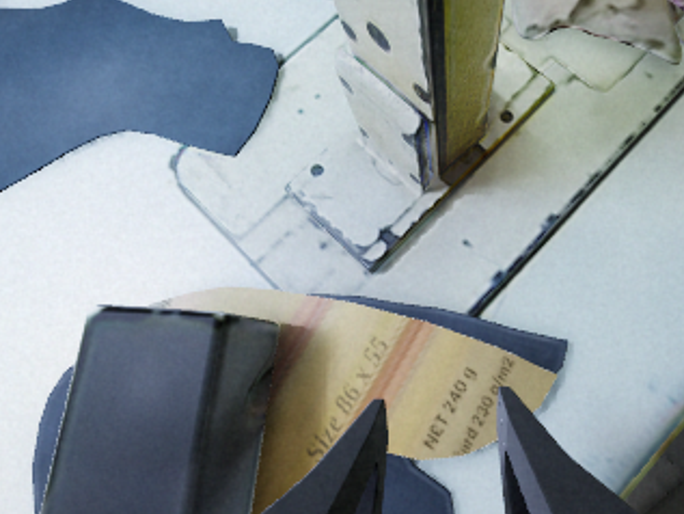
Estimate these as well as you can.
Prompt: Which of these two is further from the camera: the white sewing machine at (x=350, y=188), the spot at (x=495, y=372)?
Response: Between the spot at (x=495, y=372) and the white sewing machine at (x=350, y=188), the one that lies farther from the camera is the white sewing machine at (x=350, y=188).

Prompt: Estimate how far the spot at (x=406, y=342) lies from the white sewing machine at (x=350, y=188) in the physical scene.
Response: The actual distance between the white sewing machine at (x=350, y=188) and the spot at (x=406, y=342) is close to 8.3 cm.

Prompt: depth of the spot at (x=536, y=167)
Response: The spot at (x=536, y=167) appears at a camera distance of 19.8 cm.

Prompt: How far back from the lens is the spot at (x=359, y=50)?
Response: Seen from the camera, the spot at (x=359, y=50) lies at a depth of 15.7 cm.

